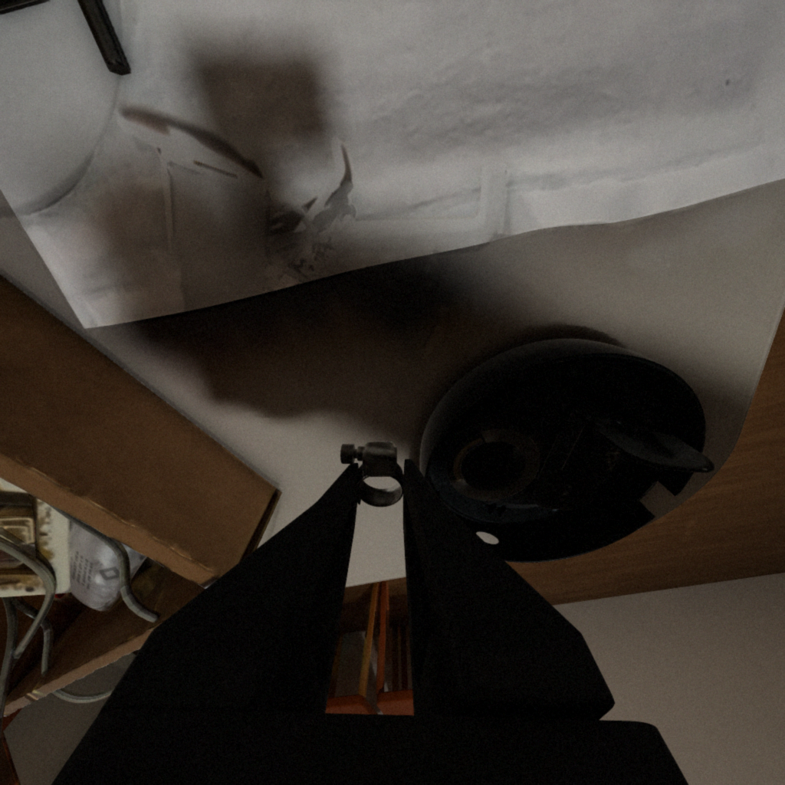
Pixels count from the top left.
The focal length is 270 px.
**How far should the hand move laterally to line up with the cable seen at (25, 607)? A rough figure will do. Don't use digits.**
left by twenty-seven centimetres

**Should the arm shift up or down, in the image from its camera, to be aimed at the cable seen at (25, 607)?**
down

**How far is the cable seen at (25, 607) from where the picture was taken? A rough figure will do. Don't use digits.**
twenty centimetres

